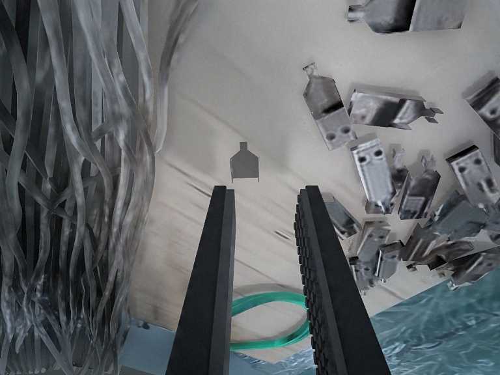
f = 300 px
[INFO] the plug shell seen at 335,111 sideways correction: 0.026 meters to the right
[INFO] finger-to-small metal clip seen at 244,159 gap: 0.028 meters
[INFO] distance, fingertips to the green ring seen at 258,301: 0.095 meters
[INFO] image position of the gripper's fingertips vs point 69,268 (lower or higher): higher
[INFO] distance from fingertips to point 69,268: 0.120 meters
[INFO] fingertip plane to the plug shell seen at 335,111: 0.022 meters
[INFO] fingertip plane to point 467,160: 0.022 meters
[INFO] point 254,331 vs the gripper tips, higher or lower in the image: lower
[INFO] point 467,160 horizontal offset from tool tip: 0.086 meters to the right
